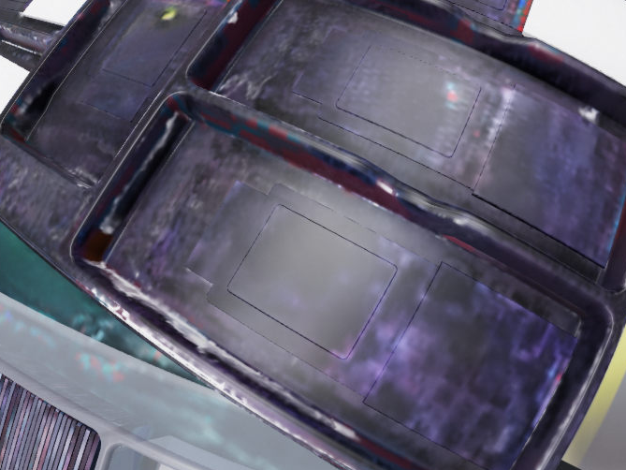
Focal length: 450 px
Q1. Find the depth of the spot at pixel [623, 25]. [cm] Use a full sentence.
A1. Relative to the camera, the spot at pixel [623, 25] sits at a depth of 13 centimetres.

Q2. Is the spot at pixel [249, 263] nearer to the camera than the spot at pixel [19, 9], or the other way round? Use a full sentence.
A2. The nearer to the camera, of the spot at pixel [19, 9] and the spot at pixel [249, 263], is the spot at pixel [249, 263].

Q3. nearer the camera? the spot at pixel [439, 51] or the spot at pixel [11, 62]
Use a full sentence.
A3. From the camera's viewpoint, the closer of the spot at pixel [439, 51] and the spot at pixel [11, 62] is the spot at pixel [439, 51].

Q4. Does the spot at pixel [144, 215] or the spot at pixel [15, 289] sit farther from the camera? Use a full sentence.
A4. Between the spot at pixel [144, 215] and the spot at pixel [15, 289], the greater distance from the camera belongs to the spot at pixel [15, 289].

